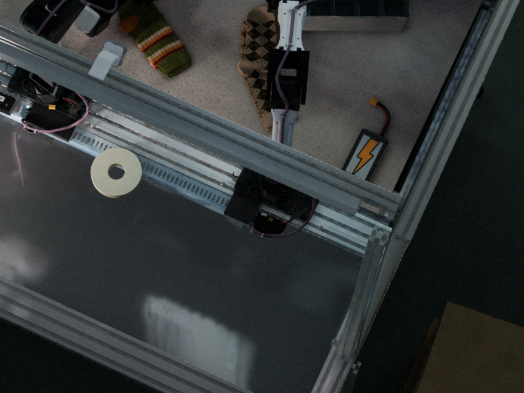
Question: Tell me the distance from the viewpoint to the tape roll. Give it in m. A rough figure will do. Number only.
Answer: 4.4

